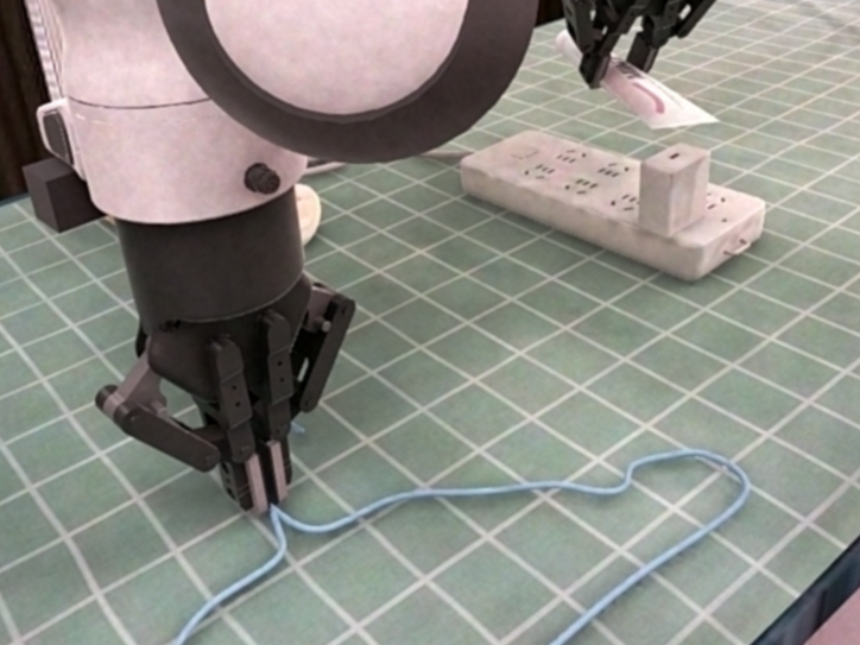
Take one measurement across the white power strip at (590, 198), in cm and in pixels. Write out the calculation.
Actual span ≈ 23.0 cm
Edges: (462, 159), (748, 246)
Apparent span = √((748 - 462)² + (246 - 159)²) = 299 px
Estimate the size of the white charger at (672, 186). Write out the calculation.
Actual span ≈ 6.5 cm
Edges: (669, 238), (676, 143)
Apparent span = √((676 - 669)² + (238 - 143)²) = 95 px
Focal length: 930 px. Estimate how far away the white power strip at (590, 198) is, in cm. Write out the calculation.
Distance from the camera = focal length · actual span / apparent span = 930 · 23.0 / 299 = 71.5 cm
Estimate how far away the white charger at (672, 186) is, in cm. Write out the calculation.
Distance from the camera = focal length · actual span / apparent span = 930 · 6.5 / 95 = 63.6 cm
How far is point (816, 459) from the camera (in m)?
0.467
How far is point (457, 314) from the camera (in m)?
0.609
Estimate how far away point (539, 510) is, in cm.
45.1
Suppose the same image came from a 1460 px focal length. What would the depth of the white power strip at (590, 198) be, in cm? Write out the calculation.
Distance from the camera = focal length · actual span / apparent span = 1460 · 23.0 / 299 = 112.3 cm
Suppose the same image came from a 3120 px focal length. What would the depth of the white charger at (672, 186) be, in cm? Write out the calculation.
Distance from the camera = focal length · actual span / apparent span = 3120 · 6.5 / 95 = 213.5 cm
